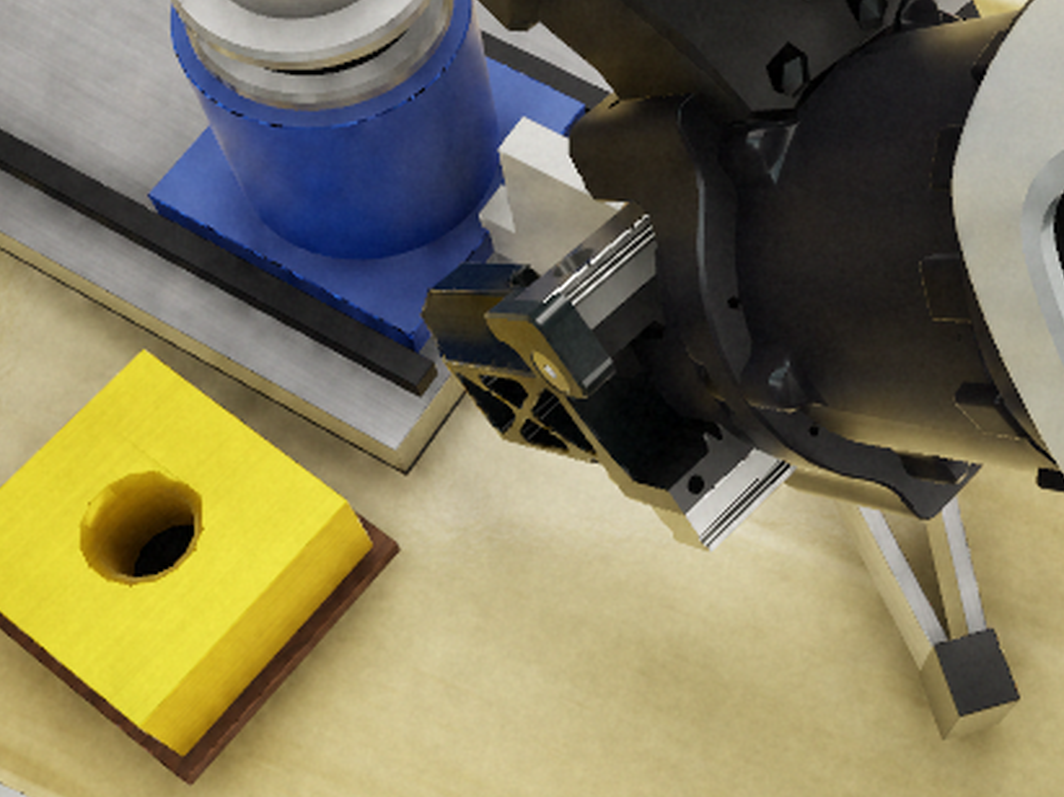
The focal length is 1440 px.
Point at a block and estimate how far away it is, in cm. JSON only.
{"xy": [156, 536], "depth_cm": 26.0}
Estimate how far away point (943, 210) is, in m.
0.131
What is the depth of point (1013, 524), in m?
0.271
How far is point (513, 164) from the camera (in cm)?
24.3
